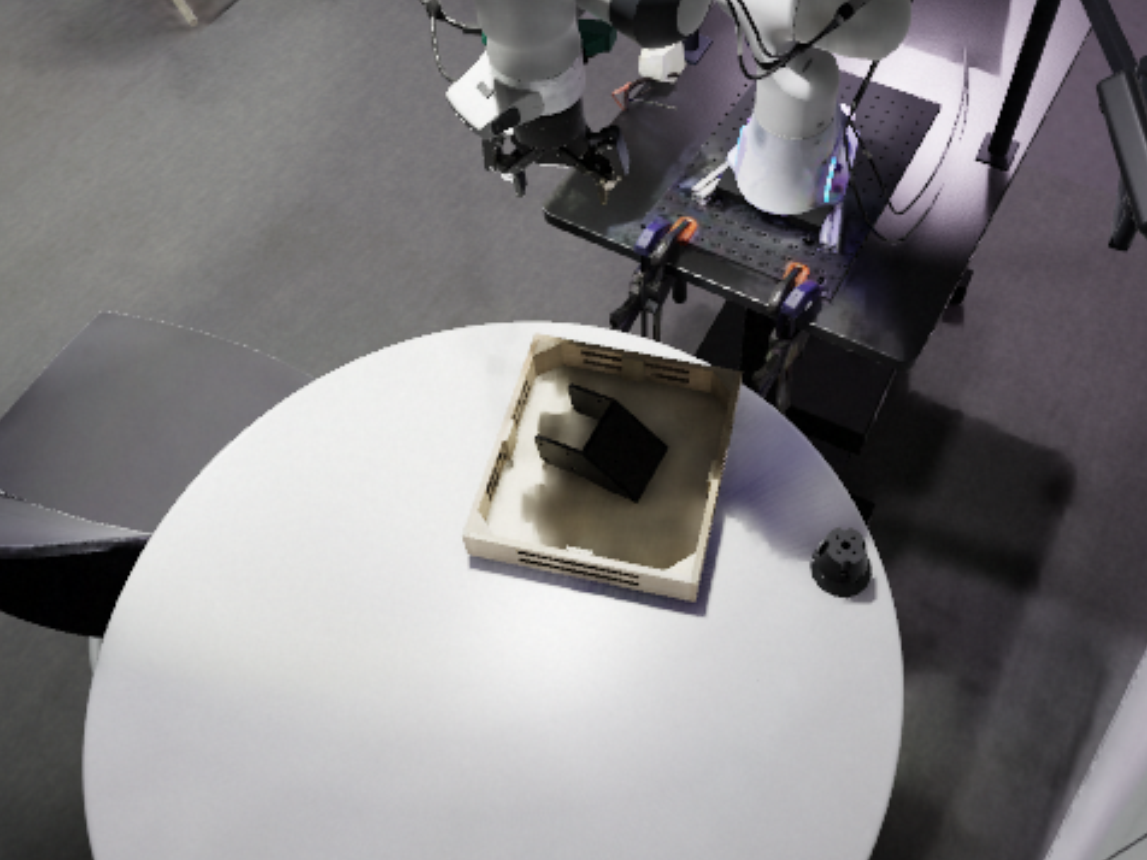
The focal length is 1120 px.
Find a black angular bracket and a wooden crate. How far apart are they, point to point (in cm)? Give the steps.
Black angular bracket: pixel (613, 461), depth ≈ 138.3 cm
Wooden crate: pixel (500, 521), depth ≈ 137.4 cm
Gap in the image plane ≈ 15.6 cm
Depth gap = 138.3 - 137.4 = 0.9 cm
Straight-line distance = √(gap in the image plane² + depth gap²) = √(15.6² + 0.9²) = 15.6 cm
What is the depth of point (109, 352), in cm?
185.1
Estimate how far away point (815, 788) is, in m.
1.198
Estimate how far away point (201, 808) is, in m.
1.171
